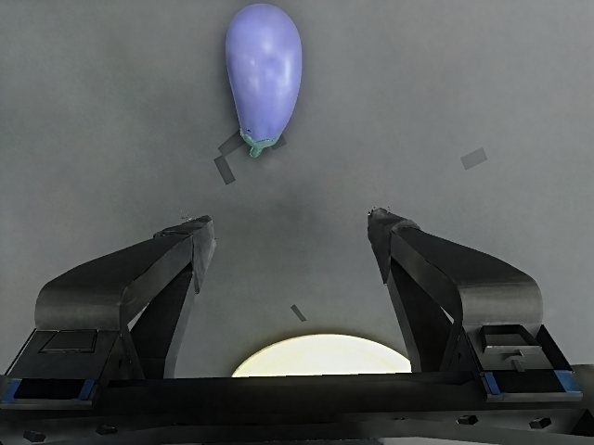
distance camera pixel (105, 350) 9.0 cm.
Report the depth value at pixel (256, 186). 27.0 cm.
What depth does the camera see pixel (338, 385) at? 8.7 cm.
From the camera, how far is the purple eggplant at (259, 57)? 19.6 cm.
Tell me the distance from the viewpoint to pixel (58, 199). 28.2 cm.
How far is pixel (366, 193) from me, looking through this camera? 26.9 cm.
